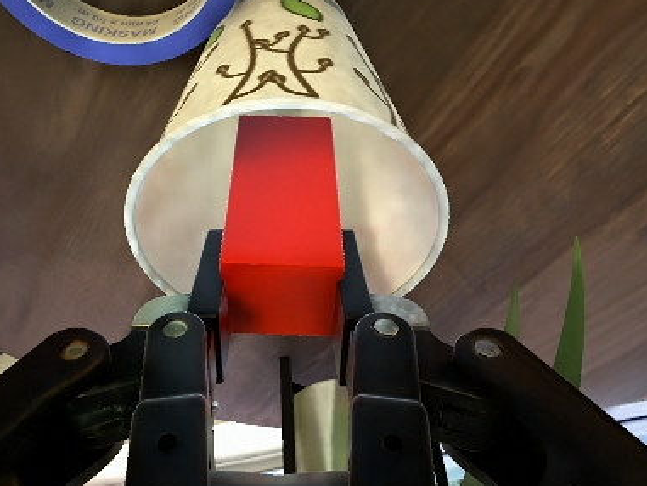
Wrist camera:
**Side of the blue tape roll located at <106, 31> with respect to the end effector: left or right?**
Left.

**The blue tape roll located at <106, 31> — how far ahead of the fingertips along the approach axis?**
87 mm.

